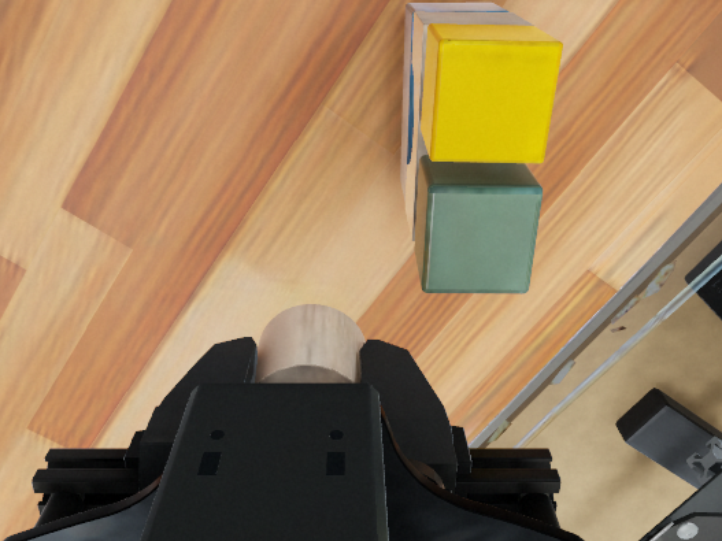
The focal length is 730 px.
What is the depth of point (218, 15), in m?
0.241
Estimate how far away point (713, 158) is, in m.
0.266
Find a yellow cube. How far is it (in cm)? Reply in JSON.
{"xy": [489, 93], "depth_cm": 16.8}
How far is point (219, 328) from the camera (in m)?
0.300
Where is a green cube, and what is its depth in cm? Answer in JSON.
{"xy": [488, 219], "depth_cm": 18.4}
